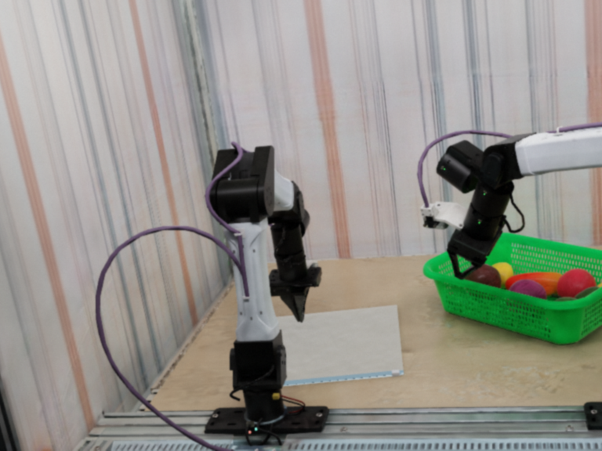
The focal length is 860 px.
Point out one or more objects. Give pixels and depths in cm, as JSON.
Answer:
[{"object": "green basket", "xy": [558, 330], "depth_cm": 152.5}]

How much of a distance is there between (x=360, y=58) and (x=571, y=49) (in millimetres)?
471

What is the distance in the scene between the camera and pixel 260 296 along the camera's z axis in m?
1.38

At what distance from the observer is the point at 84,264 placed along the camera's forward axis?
5.026 feet

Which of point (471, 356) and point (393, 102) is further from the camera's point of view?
point (393, 102)

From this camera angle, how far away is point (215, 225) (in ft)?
7.16

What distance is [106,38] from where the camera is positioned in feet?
5.47

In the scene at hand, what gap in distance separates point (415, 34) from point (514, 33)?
22.2 cm

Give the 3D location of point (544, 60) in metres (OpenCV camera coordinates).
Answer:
(0.545, -0.370, 1.921)

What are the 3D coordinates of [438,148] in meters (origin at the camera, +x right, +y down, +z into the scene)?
(0.326, -0.183, 2.037)

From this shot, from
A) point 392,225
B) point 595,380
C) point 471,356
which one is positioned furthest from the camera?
point 392,225

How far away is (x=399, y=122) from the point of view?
2037 millimetres

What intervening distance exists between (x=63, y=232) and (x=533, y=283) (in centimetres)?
87.3

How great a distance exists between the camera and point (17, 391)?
4.305 feet

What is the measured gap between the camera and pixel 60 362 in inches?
56.52

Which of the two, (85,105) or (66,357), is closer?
(66,357)

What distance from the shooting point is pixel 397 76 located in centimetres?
200.4

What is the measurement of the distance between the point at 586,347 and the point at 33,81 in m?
1.05
